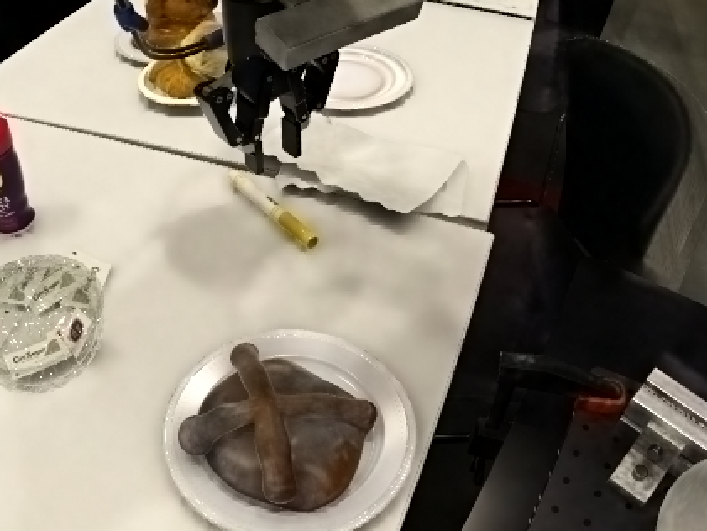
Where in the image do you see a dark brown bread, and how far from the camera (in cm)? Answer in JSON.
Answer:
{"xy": [246, 427], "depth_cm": 47.5}

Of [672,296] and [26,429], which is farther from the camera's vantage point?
[672,296]

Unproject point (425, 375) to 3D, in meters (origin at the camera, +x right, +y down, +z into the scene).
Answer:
(0.059, 0.090, 0.554)

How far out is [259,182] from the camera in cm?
72.6

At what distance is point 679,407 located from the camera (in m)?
0.46

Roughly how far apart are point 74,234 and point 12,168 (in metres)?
0.09

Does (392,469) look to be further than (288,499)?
Yes

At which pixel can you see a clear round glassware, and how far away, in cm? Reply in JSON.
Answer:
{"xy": [7, 335], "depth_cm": 47.0}

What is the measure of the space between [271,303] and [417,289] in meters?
0.13

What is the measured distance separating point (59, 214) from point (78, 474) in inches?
12.41

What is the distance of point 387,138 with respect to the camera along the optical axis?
795 mm

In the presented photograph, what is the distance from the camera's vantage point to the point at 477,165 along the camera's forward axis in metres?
0.77

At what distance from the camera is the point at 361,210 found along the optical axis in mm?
699

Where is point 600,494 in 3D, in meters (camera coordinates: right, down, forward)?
(0.178, 0.164, 0.452)

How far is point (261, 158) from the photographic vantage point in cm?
60.1

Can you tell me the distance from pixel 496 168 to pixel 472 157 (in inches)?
1.27

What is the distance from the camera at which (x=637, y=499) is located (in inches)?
17.40

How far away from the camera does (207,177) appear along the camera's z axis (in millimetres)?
730

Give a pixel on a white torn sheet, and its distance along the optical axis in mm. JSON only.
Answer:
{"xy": [439, 170], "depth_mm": 743}

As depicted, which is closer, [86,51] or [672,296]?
[672,296]
